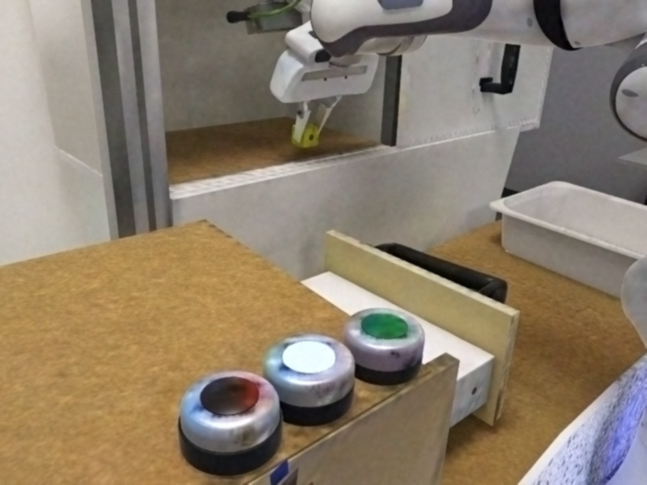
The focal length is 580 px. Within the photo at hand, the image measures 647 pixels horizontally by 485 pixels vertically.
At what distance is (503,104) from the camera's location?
4.186 feet

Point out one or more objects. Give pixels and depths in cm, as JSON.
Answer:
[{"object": "dark-centred silver button", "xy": [236, 434], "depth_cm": 37.3}, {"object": "green-centred button", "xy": [407, 355], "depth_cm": 47.1}, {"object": "white plastic tub", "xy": [579, 247], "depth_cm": 112.2}, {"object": "green button lens", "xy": [391, 327], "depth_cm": 48.8}, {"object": "dark button lens", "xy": [218, 402], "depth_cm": 39.0}]

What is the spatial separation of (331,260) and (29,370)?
1.686 ft

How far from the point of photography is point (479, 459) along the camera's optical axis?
71.3cm

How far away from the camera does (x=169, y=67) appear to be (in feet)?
3.678

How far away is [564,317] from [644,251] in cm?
38.5

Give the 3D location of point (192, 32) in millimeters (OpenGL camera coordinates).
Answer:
(-255, 409, -1128)

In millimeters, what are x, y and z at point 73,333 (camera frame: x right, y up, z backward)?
(-225, -82, -522)

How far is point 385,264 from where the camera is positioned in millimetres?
823

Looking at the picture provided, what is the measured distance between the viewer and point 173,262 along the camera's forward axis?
2.175 ft

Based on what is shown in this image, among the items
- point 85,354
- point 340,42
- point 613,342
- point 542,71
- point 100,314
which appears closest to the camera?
point 85,354

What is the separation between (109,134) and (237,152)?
357 mm

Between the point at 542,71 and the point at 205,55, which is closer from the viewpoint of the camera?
the point at 205,55

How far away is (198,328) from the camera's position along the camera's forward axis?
542mm

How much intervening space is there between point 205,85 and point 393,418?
89.5 cm

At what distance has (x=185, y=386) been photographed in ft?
1.524

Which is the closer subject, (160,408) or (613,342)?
(160,408)

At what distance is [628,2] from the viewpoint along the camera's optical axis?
539mm
